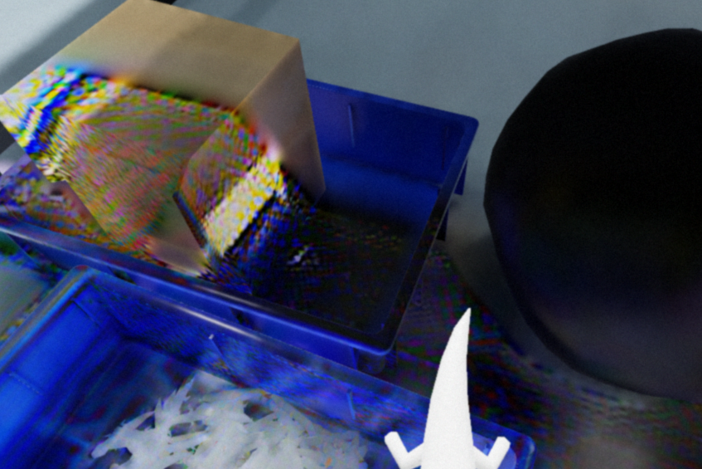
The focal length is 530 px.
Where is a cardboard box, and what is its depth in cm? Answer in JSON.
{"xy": [203, 189], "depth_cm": 61.1}
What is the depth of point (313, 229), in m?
0.892
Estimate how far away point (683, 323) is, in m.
0.535
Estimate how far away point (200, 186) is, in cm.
60.4
